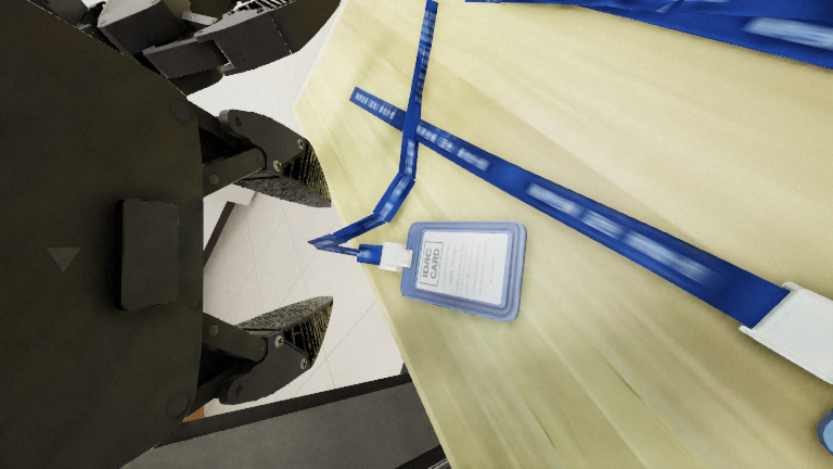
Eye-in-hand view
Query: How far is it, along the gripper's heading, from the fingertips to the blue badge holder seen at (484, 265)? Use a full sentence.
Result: In the pointing direction, the distance still to close between the jaws and the blue badge holder seen at (484, 265) is 3.0 cm.
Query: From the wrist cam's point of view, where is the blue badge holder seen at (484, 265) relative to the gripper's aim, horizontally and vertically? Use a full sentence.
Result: Depth aside, aligning with the blue badge holder seen at (484, 265) needs a move of 10.5 cm to the right and 1.0 cm down.
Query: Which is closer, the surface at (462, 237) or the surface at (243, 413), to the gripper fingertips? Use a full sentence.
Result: For the surface at (462, 237) versus the surface at (243, 413), the item nearer the tool tip is the surface at (462, 237).
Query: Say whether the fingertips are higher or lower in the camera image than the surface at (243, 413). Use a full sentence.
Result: The fingertips are higher in the camera image.
